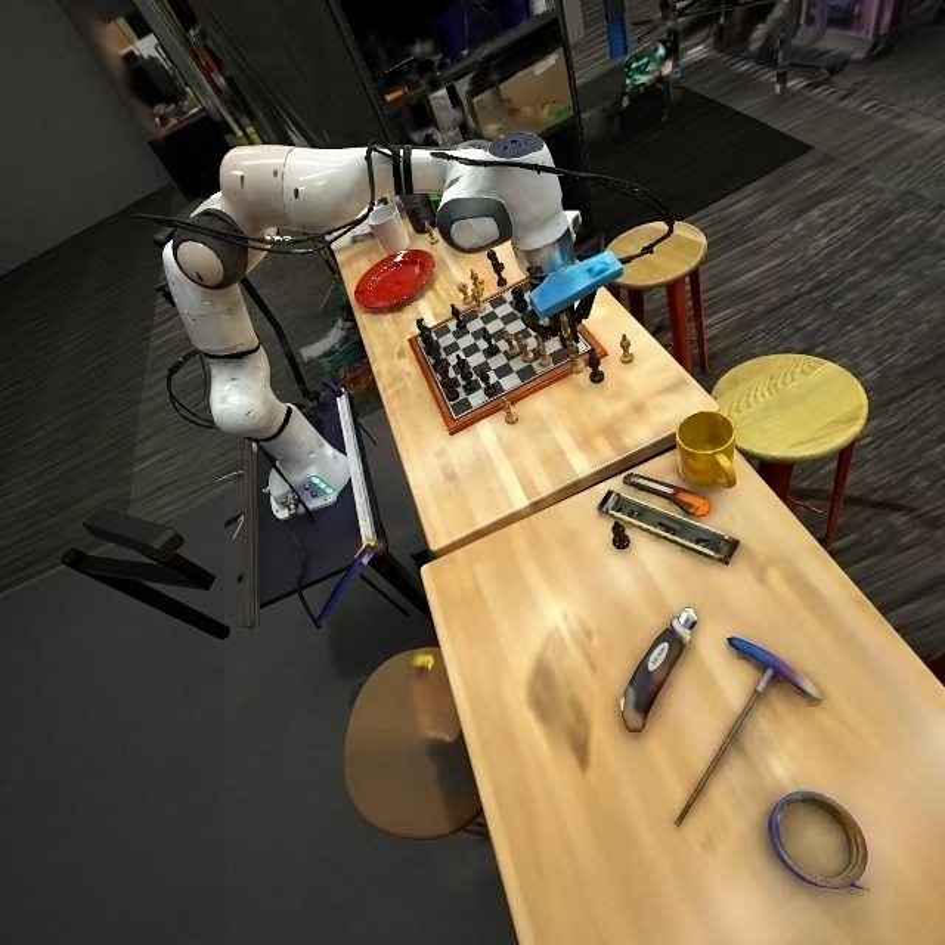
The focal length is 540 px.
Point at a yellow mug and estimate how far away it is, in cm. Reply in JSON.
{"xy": [706, 431], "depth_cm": 90.3}
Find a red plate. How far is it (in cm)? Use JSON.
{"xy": [394, 272], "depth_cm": 163.7}
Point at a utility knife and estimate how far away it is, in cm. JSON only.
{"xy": [631, 700], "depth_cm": 73.3}
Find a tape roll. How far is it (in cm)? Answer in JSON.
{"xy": [826, 802], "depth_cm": 58.9}
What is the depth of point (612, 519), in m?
0.93
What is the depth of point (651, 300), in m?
2.64
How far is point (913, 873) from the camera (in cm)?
57.2
